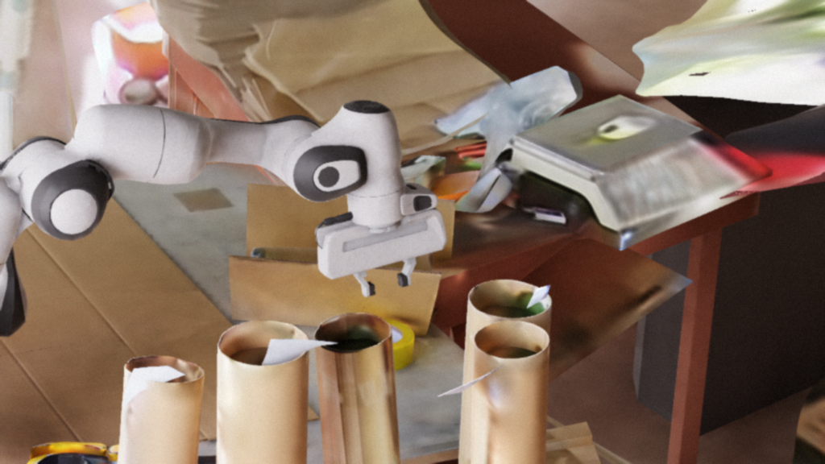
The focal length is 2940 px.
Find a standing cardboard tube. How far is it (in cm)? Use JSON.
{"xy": [151, 438], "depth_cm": 425.5}
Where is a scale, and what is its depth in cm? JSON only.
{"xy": [635, 155], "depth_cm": 544.5}
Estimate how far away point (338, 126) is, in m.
4.295
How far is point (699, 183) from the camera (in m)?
5.529
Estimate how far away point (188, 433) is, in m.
4.272
